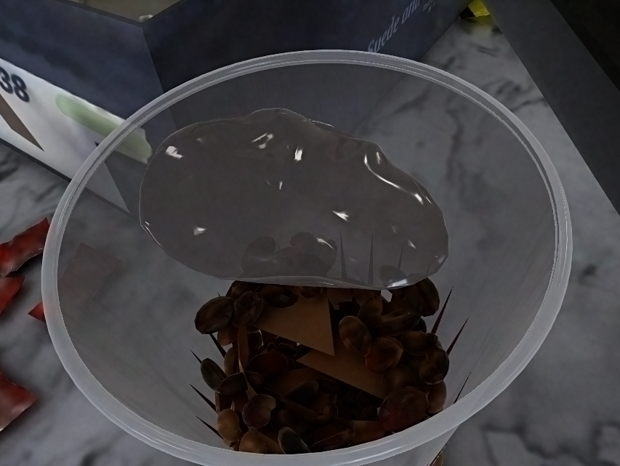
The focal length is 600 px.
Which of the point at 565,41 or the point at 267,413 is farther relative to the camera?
the point at 267,413

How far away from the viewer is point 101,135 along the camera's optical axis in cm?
23.0

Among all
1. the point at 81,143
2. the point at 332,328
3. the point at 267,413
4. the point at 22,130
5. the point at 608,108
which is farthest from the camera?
the point at 22,130

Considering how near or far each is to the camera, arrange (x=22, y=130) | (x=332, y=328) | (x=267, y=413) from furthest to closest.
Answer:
(x=22, y=130) > (x=332, y=328) > (x=267, y=413)

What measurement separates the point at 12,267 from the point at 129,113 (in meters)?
0.108

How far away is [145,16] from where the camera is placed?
378 millimetres

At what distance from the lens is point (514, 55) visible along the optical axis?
333mm

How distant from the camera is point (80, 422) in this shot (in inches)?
8.77

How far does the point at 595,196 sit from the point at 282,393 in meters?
0.180

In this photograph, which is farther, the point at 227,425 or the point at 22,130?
the point at 22,130

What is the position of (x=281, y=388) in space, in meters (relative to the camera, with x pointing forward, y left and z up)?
(0.162, 0.008, -0.042)

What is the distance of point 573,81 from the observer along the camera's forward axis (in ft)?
0.167

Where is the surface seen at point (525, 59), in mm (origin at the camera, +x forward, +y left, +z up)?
(67, -24, 19)

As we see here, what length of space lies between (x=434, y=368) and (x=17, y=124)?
0.235 metres

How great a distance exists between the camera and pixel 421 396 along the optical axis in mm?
137

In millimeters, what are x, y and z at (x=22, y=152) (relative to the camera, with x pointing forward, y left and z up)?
(315, 150, 42)

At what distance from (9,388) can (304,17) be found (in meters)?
0.175

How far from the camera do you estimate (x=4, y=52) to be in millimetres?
225

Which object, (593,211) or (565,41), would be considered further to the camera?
(593,211)

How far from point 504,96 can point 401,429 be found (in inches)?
8.89

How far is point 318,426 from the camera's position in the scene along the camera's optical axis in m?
0.147

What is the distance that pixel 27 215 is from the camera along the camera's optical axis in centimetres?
29.2

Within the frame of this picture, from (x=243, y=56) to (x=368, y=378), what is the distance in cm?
11.2
